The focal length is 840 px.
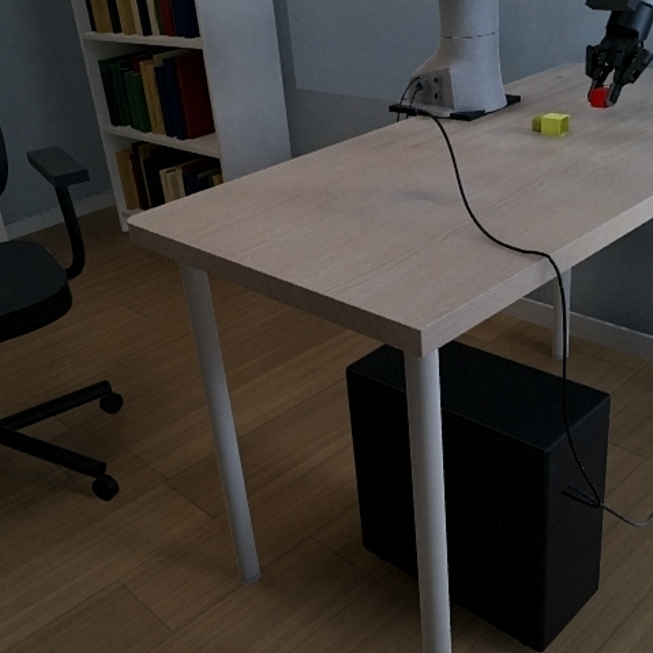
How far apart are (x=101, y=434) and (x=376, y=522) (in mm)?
857

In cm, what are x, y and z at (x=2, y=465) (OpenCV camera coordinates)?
(-78.1, 33.5, 201.7)

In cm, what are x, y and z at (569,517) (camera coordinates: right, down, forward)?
(37.4, 29.4, 129.3)

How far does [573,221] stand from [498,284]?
21.2 centimetres

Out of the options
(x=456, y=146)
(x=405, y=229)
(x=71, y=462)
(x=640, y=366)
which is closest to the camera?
(x=405, y=229)

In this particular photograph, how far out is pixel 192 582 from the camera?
160.6 cm

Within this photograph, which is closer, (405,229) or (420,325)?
(420,325)

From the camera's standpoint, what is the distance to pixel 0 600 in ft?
5.295

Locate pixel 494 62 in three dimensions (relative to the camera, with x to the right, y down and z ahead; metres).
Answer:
(0.320, -0.504, 1.588)

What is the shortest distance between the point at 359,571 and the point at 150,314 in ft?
4.483

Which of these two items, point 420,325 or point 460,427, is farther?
point 460,427

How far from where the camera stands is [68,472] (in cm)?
196.5

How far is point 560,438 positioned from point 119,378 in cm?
146.0

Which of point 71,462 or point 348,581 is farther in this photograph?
point 71,462

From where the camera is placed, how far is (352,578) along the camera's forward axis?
5.165 feet

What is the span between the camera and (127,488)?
1.887 meters

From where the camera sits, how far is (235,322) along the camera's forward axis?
8.464 feet

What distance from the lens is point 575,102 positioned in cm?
163.2

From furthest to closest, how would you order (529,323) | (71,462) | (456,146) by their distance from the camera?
(529,323)
(71,462)
(456,146)

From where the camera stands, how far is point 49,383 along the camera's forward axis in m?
2.351

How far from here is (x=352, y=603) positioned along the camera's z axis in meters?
1.520

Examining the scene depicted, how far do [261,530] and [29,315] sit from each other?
636mm

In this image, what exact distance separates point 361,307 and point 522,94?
100.4 cm
